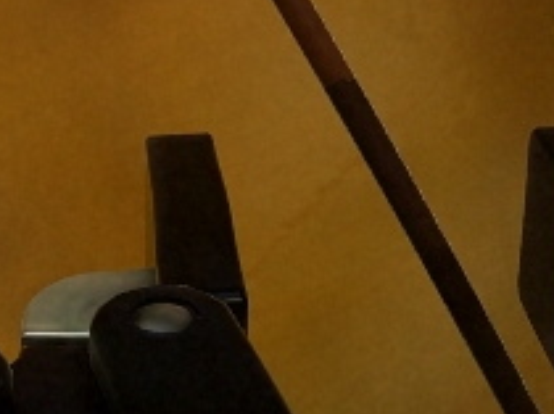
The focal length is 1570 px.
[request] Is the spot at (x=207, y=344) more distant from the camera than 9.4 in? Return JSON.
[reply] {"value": false}
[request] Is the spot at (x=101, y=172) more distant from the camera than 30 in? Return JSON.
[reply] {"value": false}
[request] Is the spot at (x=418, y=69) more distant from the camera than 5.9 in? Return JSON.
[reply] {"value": true}
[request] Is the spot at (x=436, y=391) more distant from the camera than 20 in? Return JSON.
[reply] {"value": false}
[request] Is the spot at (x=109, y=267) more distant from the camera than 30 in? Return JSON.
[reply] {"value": false}
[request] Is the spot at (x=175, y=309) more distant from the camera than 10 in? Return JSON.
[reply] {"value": false}
